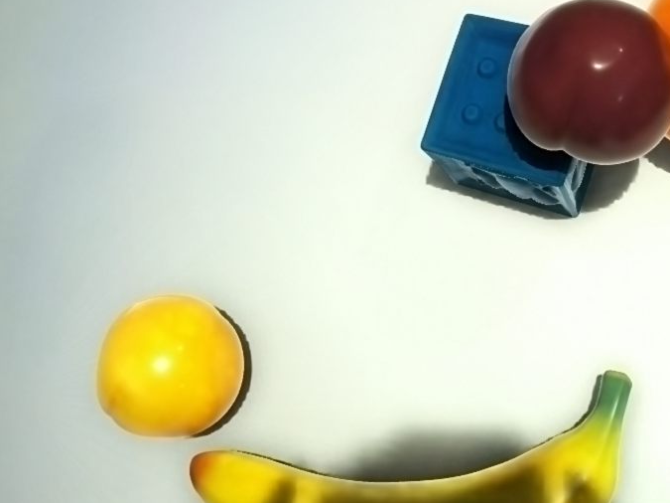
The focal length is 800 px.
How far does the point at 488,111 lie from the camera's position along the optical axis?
28.3 centimetres

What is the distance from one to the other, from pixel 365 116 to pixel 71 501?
0.223m

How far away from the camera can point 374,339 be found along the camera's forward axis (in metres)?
0.340

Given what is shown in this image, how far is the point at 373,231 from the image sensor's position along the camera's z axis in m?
0.348

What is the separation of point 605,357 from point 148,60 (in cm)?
26.8

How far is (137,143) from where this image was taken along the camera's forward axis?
1.333ft

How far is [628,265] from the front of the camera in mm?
304

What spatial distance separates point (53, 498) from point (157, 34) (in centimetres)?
23.2

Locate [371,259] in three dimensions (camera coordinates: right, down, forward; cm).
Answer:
(1.6, 0.3, 34.6)

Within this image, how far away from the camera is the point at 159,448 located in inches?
14.59

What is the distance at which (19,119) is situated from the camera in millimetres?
440

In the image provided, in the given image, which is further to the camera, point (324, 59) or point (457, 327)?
point (324, 59)

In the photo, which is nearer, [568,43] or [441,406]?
[568,43]

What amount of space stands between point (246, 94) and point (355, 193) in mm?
79

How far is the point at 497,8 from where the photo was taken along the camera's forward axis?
343 mm

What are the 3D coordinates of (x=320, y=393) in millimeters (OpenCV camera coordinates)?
(-6, 60, 345)

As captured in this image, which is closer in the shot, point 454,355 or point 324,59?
point 454,355
